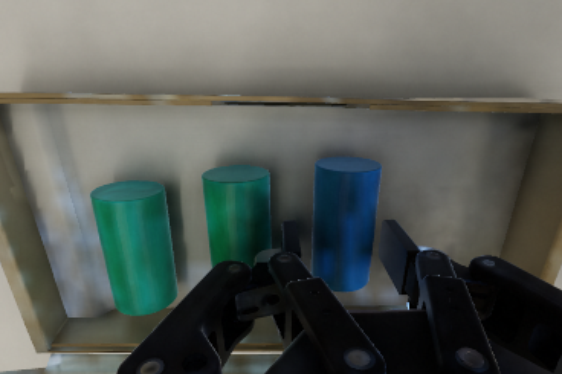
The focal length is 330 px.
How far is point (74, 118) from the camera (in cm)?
15.2
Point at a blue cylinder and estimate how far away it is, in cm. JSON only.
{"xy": [338, 185], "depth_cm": 14.1}
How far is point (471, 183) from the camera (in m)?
0.172
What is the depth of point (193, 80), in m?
0.163
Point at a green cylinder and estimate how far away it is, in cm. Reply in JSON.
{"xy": [135, 263], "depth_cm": 15.1}
